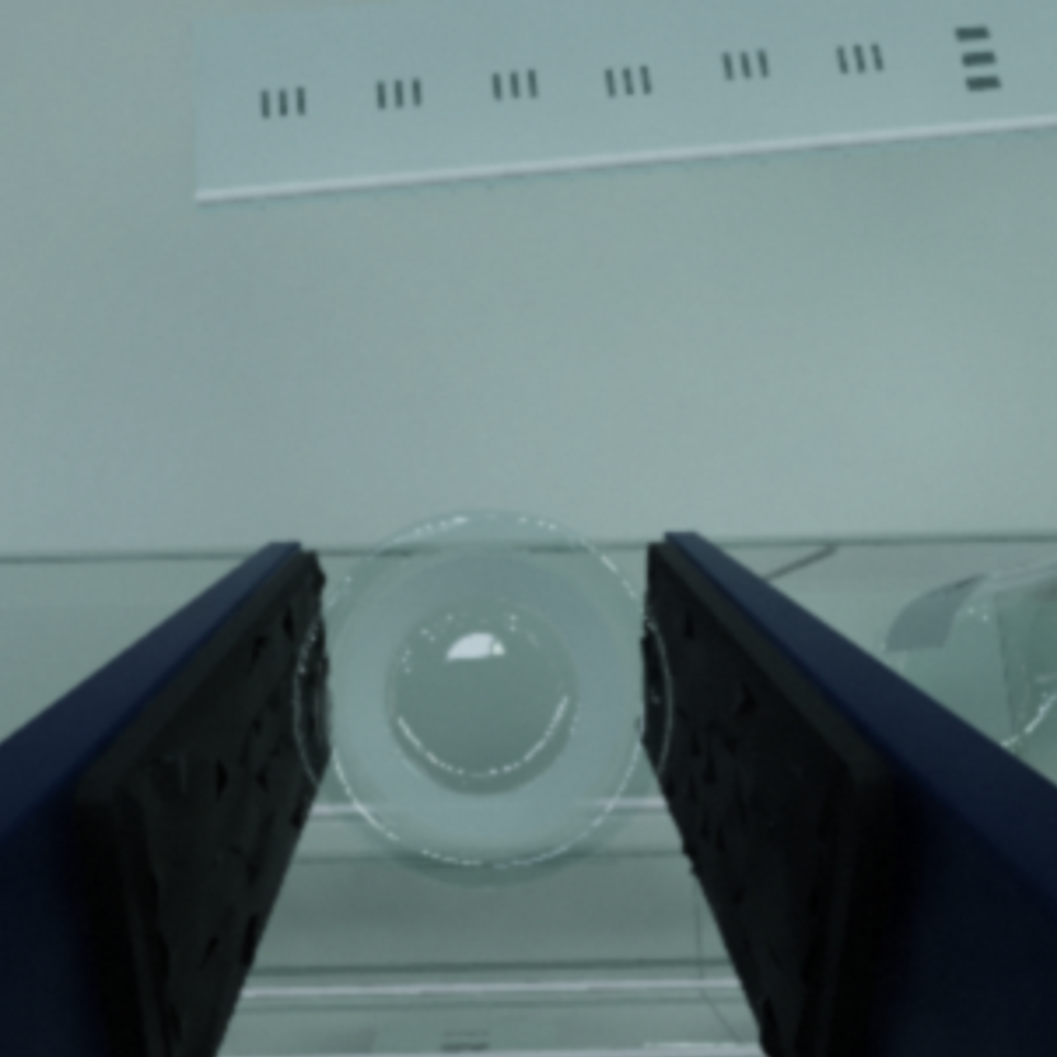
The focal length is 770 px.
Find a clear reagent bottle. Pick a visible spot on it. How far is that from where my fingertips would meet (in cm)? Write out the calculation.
Where the fingertips would meet: at (484, 649), depth ≈ 9.0 cm
Clear reagent bottle: at (540, 747), depth ≈ 15.0 cm
Forward = object depth - fingertip depth = 15.0 - 9.0 = 6.0 cm
Right of the fingertips ≈ 1.1 cm
Down from the fingertips ≈ 2.6 cm
Straight-line distance = √(forward² + right² + down²) = √(6.0² + 1.1² + 2.6²) = 6.6 cm
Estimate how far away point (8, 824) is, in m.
0.035
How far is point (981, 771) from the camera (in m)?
0.037
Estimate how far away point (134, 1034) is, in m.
0.042
